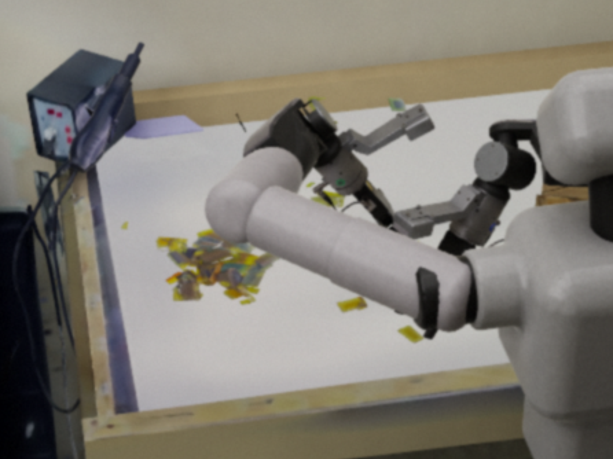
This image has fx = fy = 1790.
more remote of the surface at <583, 441> and the lavender sheet near <145, 129>	the lavender sheet near <145, 129>
farther item, the surface at <510, 259> vs the hot air gun handle near <96, 138>	the hot air gun handle near <96, 138>
direct distance the lavender sheet near <145, 129>–the hot air gun handle near <96, 138>	0.18 m
camera-to-surface at <591, 142> distance	2.05 m
the surface at <554, 282>–the surface at <26, 412> distance	1.53 m
range offset the surface at <22, 223> behind the surface at <308, 215>	0.95 m
the surface at <26, 412> rearward offset from the surface at <554, 282>	1.26 m
